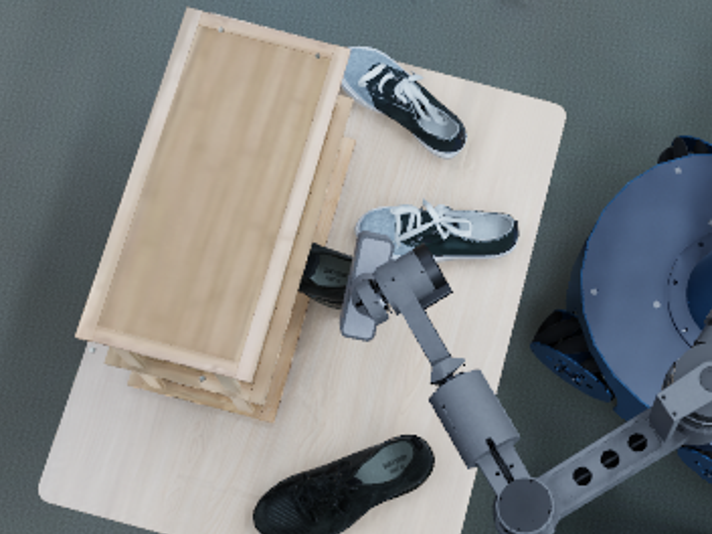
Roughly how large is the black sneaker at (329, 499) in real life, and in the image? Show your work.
True size ~ 27.4 cm
Opposite edges: (255, 527), (434, 461)
Size in the image = sqrt((434 - 255)**2 + (527 - 461)**2) = 191 px
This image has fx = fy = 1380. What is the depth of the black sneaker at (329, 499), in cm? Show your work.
Distance = focal length * true size / size in the image = 1380 * 27.4 / 191 = 198.0 cm
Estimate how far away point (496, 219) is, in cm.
215.7
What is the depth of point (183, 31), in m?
1.844
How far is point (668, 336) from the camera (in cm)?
245.5
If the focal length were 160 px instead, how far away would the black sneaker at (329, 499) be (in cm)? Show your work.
Distance = focal length * true size / size in the image = 160 * 27.4 / 191 = 23.0 cm
